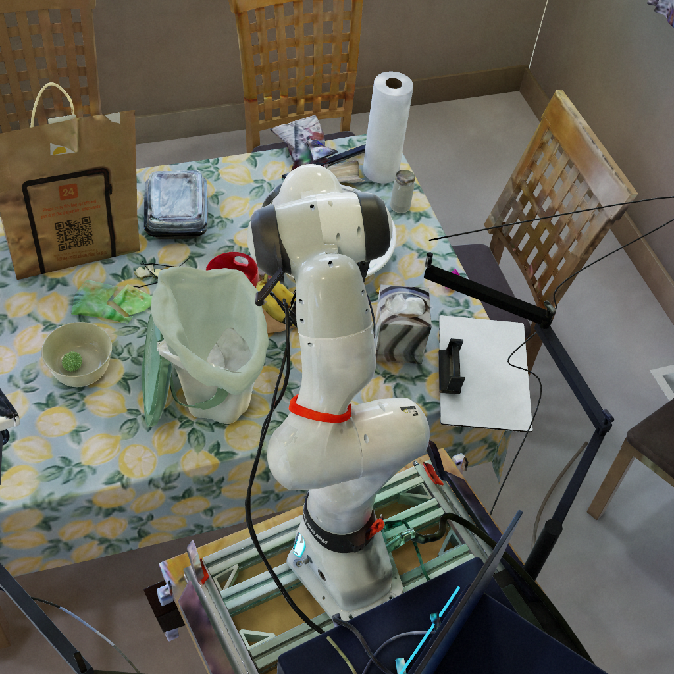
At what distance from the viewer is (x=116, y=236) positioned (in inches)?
88.70

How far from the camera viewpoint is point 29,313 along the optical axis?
7.133ft

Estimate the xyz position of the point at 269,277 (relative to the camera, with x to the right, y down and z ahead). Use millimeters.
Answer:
(-158, -140, 2284)

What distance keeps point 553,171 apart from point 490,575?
4.639 feet

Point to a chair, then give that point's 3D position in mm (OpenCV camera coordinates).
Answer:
(603, 176), at (647, -390, 2358)

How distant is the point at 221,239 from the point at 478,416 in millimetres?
763

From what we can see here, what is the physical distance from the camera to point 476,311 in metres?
2.278

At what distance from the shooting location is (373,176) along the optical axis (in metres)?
2.515

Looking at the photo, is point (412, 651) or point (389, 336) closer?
point (412, 651)

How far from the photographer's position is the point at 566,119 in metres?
2.481

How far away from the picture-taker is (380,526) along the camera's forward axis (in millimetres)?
1638

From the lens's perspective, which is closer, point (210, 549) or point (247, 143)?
point (210, 549)

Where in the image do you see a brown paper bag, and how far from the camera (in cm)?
(58, 164), 208.7 cm

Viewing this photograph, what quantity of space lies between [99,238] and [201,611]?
0.962 m

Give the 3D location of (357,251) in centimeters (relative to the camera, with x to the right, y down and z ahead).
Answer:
(3.0, -12.6, 144.2)

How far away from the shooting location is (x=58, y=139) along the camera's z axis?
80.88 inches

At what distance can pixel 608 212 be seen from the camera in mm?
2345

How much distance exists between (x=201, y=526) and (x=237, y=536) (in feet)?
1.216

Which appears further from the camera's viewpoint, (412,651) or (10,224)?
(10,224)

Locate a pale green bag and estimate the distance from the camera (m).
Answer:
(195,320), 2.044 m
